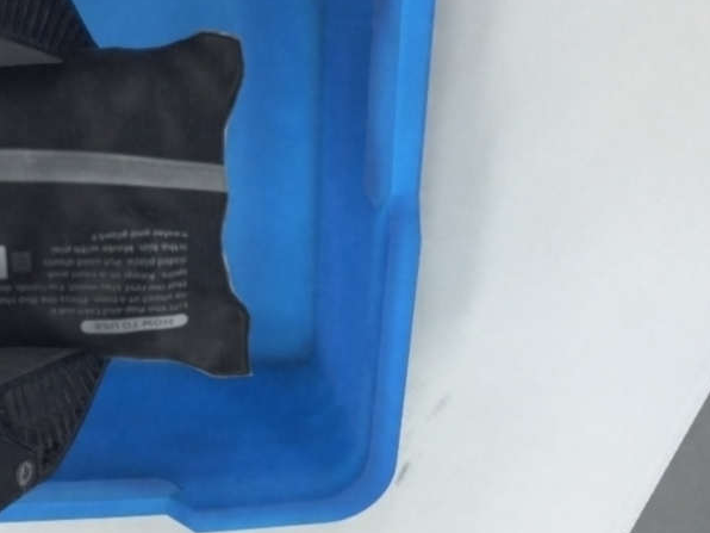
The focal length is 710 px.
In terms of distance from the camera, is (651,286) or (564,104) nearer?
(564,104)

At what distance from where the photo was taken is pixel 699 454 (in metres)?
1.362

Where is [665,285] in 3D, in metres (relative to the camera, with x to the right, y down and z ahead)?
(0.148, 0.009, 0.338)

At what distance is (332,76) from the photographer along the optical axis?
0.884ft

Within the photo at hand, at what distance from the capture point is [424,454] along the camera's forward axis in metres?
0.359

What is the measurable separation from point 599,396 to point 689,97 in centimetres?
15.0

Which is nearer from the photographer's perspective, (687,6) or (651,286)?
(687,6)

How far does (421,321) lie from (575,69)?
129 millimetres

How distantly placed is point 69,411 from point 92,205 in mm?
47

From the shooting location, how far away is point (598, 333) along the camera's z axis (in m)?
0.344

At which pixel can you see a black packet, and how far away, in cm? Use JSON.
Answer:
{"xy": [103, 245], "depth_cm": 15.5}

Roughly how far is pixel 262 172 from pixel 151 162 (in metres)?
0.135

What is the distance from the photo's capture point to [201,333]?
6.71 inches

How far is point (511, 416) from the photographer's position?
0.356 m

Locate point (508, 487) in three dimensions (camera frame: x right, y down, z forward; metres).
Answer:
(0.080, 0.116, 0.373)

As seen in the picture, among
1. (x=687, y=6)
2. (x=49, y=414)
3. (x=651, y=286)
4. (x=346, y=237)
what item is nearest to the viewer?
(x=49, y=414)

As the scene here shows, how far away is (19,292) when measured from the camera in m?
0.159

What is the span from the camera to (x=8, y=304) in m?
0.160
